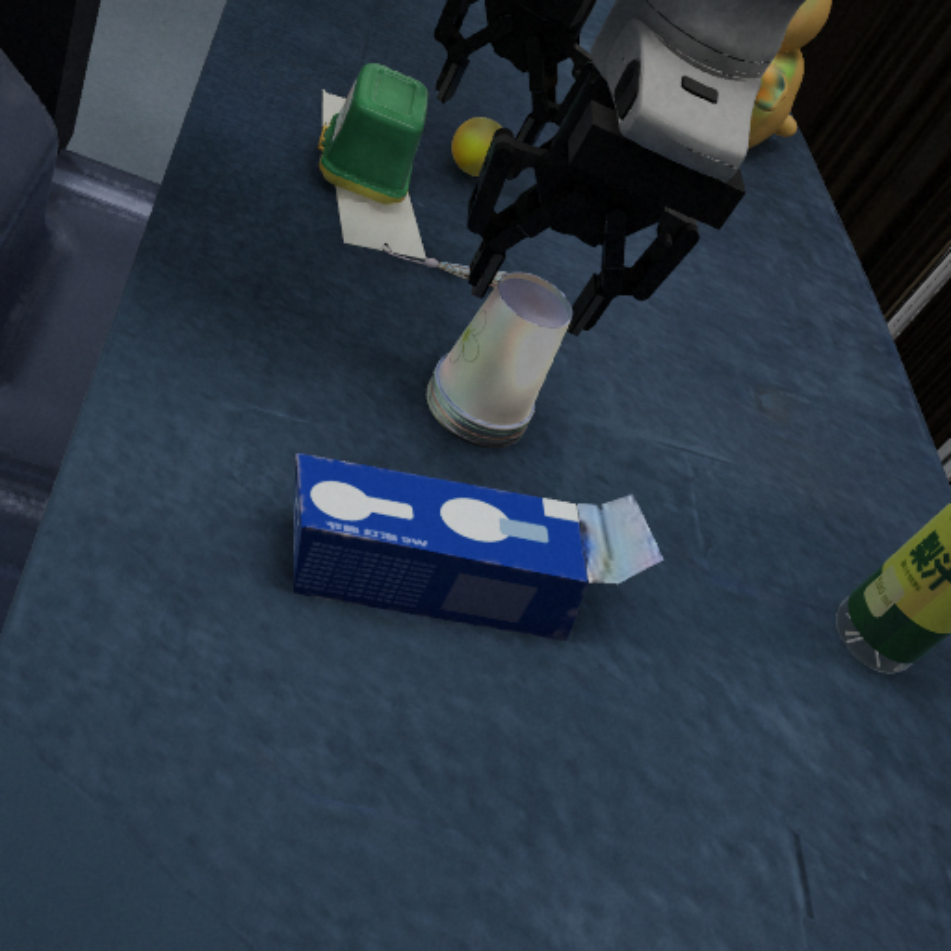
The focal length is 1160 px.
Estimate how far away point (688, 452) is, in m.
0.885
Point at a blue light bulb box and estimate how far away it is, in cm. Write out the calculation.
Location: (405, 535)
Edge pixels: (464, 624), (481, 486)
Apparent size = √((481 − 464)² + (624 − 486)²) = 139 px
True size ≈ 8.2 cm
Depth = focal length × true size ÷ apparent size = 1160 × 8.2 ÷ 139 = 68.4 cm
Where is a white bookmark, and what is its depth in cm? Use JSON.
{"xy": [361, 214], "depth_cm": 90.9}
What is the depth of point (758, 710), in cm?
73.6
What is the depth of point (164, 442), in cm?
67.8
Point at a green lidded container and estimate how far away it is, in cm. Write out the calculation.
Location: (366, 132)
Edge pixels: (357, 183), (401, 74)
Apparent size = √((401 − 357)² + (183 − 74)²) = 118 px
True size ≈ 9.7 cm
Depth = focal length × true size ÷ apparent size = 1160 × 9.7 ÷ 118 = 95.4 cm
